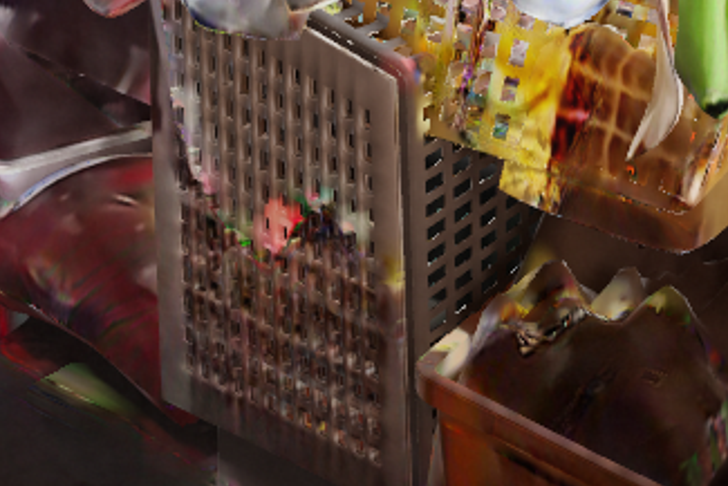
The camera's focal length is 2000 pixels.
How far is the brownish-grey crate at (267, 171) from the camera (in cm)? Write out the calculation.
True size ≈ 31.8 cm
Edges: (152, 162), (483, 302)
Size in pixels = √((483 - 152)² + (302 - 162)²) = 359 px
Distance from the camera = focal length × true size / size in pixels = 2000 × 31.8 / 359 = 177.2 cm
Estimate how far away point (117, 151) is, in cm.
206.2
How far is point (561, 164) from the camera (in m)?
1.56
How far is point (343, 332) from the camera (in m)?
1.71
